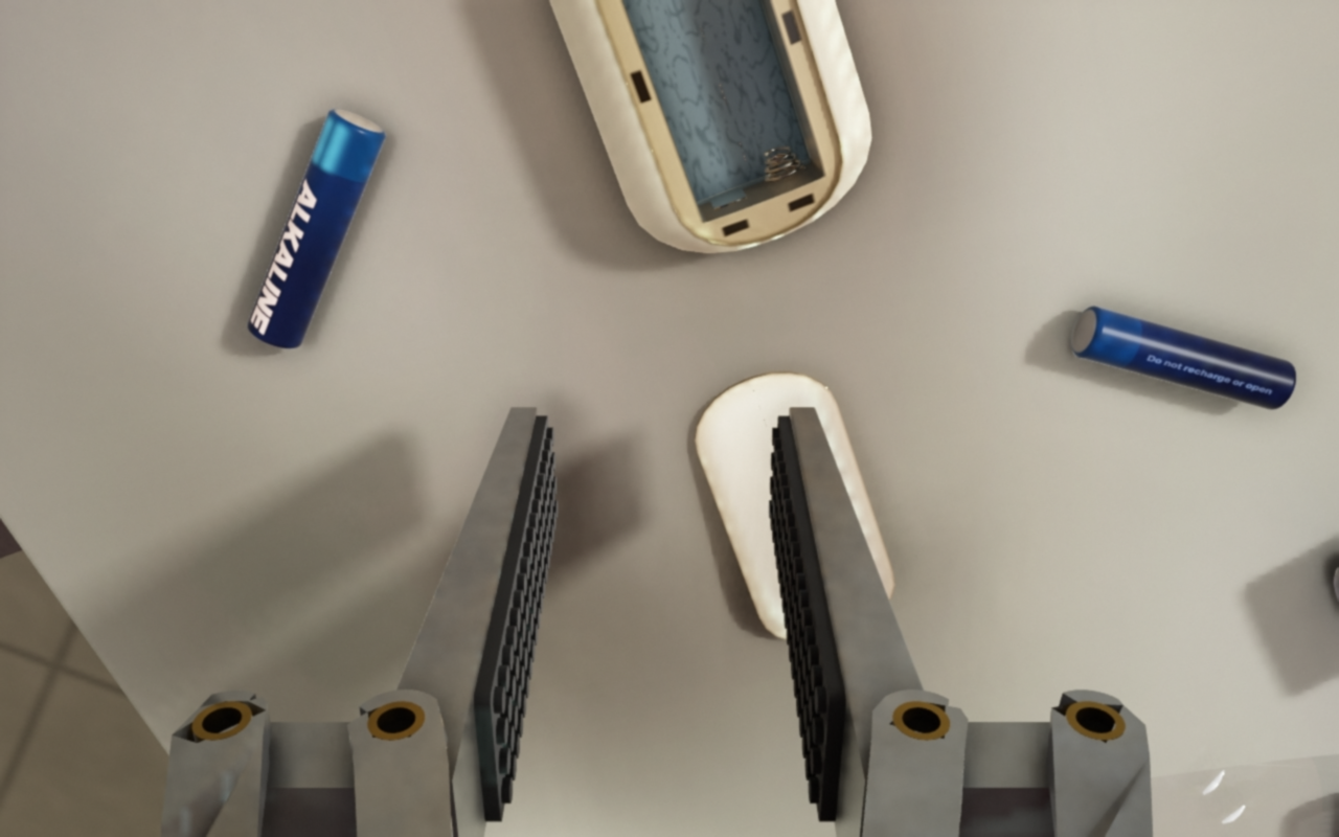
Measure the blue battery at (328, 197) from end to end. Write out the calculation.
Physical span ≈ 4.4 cm
Edges: (271, 345), (360, 116)
Apparent span = √((360 − 271)² + (345 − 116)²) = 246 px
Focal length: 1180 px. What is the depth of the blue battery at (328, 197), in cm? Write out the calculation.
Distance = focal length × physical span / apparent span = 1180 × 4.4 / 246 = 21.1 cm
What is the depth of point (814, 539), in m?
0.165
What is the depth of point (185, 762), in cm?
11.9
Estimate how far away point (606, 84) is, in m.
0.190
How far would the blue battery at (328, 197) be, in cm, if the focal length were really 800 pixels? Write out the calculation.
Distance = focal length × physical span / apparent span = 800 × 4.4 / 246 = 14.3 cm
